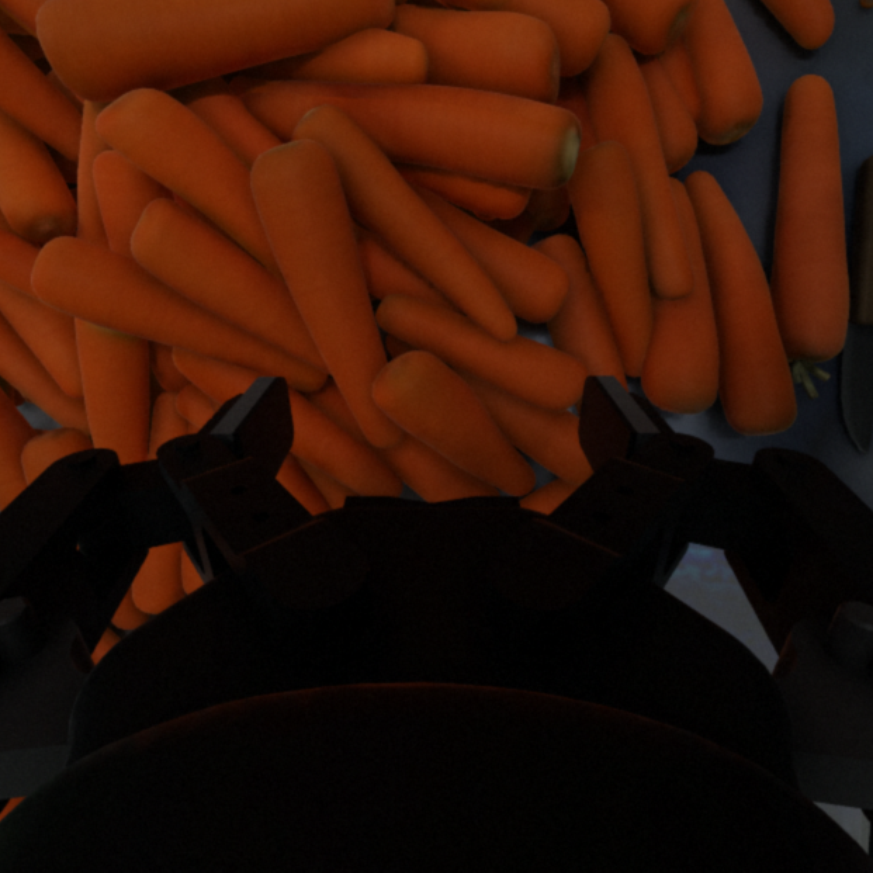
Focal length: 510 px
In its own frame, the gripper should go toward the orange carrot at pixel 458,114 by 0.011 m to the right and 0.087 m up.
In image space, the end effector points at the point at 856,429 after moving down.
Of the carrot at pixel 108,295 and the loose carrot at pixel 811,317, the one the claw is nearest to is the carrot.
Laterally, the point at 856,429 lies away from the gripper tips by 0.297 m to the right.
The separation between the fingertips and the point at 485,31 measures 0.241 m.
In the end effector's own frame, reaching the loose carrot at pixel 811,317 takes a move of 0.239 m to the right, 0.024 m down and 0.182 m forward.
